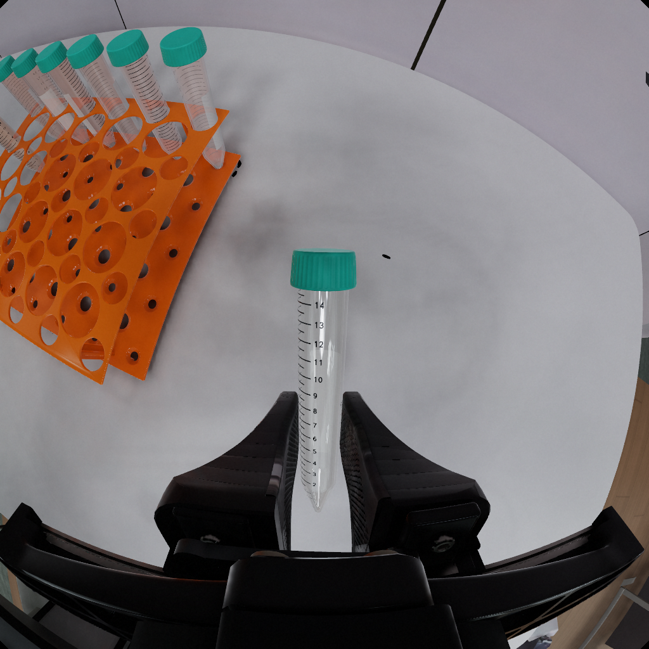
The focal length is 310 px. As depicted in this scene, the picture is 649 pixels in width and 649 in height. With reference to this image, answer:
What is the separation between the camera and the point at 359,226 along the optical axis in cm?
20.9

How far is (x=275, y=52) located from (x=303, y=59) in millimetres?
30

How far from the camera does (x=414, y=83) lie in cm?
23.5

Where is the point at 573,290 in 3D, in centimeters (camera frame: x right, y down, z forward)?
(23.6, -3.2, 22.8)

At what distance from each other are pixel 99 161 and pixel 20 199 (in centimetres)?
10.9

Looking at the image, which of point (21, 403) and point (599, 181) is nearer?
point (21, 403)

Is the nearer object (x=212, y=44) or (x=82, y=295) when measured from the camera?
(x=82, y=295)

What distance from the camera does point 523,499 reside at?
201mm

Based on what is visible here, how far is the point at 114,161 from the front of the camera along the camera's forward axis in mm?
139

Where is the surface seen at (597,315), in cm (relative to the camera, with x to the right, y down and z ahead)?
(27.6, -0.9, 23.0)

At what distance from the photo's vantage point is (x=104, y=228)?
0.180 metres

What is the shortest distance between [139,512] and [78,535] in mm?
80

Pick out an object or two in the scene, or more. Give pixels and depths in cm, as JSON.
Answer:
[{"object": "orange test tube rack", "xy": [26, 248], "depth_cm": 12.7}, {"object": "green capped test tube", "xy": [199, 96], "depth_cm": 12.1}]

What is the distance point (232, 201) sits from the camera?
0.662 ft

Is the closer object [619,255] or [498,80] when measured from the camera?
[498,80]

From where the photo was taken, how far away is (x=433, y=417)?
20.0cm

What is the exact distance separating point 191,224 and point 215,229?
0.058ft

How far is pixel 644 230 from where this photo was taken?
267 millimetres
